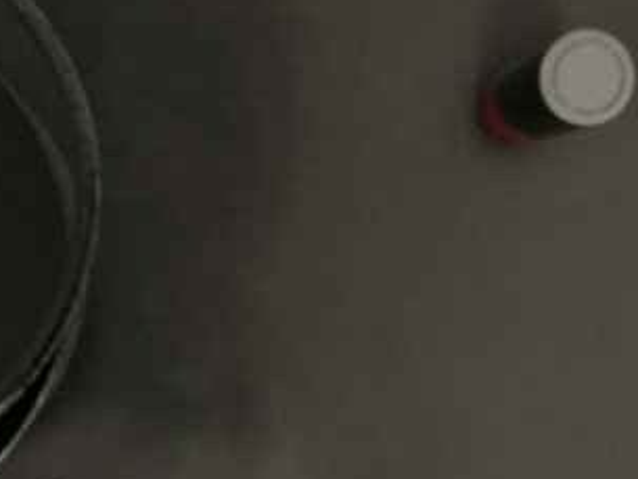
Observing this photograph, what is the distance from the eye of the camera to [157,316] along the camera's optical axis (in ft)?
1.53

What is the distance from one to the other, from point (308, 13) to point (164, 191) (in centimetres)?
12.0

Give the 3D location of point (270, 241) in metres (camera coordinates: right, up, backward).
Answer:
(-0.026, -0.001, -0.476)

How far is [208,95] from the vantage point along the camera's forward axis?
0.47 m

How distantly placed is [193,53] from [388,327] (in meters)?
0.18

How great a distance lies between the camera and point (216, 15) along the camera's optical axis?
18.67 inches

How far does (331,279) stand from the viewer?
48.1cm

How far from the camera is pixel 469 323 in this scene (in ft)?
1.61

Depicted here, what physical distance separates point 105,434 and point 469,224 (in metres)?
0.22

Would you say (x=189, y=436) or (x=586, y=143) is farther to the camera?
(x=586, y=143)

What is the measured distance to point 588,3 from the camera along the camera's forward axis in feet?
1.66

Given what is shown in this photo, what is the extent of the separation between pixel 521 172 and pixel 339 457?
0.18m

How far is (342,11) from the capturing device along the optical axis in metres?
0.48

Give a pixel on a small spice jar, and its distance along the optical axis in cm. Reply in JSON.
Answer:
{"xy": [511, 126], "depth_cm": 45.6}

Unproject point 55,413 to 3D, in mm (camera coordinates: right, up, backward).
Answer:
(-139, -92, -457)

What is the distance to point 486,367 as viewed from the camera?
1.616 ft
